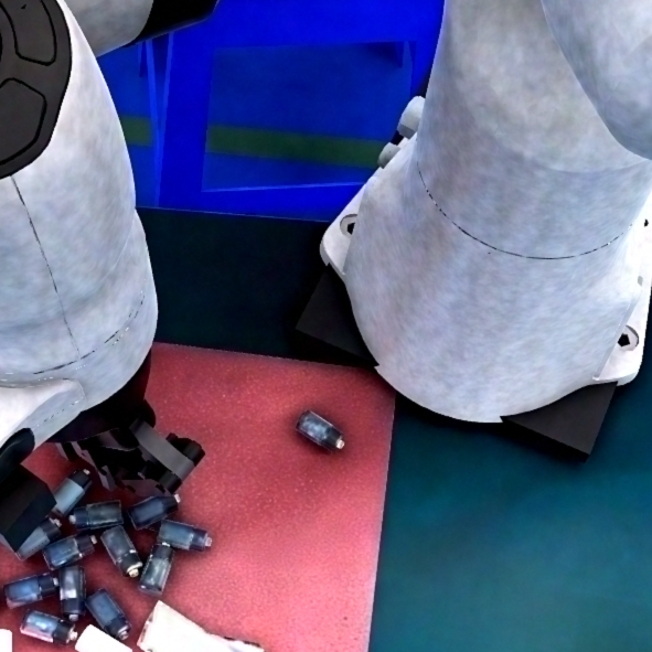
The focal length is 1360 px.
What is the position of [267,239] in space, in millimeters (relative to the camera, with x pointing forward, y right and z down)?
(775, -33, -48)

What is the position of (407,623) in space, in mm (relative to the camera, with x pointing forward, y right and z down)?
(675, 41, 149)

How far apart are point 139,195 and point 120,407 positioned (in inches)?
44.99

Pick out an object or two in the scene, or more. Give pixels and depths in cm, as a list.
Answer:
- pale flat sheet (180,649): 65.4 cm

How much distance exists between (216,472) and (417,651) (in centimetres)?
13.8

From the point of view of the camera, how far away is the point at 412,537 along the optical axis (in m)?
0.697

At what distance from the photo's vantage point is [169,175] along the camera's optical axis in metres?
1.475

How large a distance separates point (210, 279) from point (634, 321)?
0.235 m

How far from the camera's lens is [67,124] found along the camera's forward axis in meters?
0.384

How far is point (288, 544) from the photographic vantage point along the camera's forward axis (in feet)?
2.257

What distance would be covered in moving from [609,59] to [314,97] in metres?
1.379

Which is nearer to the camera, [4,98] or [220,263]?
[4,98]

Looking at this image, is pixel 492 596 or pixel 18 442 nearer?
pixel 18 442

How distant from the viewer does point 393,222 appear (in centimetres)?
67.3

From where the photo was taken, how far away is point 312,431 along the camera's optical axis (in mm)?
708

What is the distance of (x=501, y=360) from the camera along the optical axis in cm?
68.4

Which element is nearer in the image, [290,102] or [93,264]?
[93,264]

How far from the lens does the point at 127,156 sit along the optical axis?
1.435 ft
